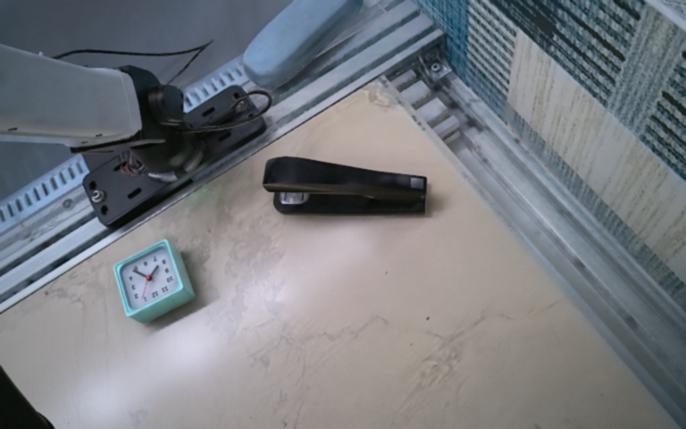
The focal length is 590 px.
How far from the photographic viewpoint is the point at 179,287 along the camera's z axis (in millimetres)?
547

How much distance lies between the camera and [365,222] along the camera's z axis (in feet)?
1.886

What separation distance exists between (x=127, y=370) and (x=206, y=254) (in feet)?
0.427

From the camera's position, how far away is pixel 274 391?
0.520 metres

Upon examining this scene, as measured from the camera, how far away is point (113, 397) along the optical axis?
0.545 m

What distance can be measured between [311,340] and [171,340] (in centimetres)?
13.5

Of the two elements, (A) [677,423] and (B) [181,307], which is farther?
(B) [181,307]

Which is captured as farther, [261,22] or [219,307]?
[261,22]

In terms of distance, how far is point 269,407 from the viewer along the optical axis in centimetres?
51.5

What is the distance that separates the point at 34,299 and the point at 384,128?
0.400m

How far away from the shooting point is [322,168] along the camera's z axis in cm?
54.5

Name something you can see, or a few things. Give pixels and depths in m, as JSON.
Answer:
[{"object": "black stapler", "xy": [295, 183], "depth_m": 0.538}, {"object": "mint green alarm clock", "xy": [164, 281], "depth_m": 0.553}, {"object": "light blue rounded case", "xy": [271, 49], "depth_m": 0.644}]

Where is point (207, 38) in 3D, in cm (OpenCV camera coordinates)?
(-16.4, -21.3, 72.1)

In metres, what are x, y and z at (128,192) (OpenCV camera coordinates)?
(-0.225, -0.023, 0.621)

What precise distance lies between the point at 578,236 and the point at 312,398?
0.978ft

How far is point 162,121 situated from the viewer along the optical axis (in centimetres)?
52.3

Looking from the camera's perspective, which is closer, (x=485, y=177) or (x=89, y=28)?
(x=485, y=177)

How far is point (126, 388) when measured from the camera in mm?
547
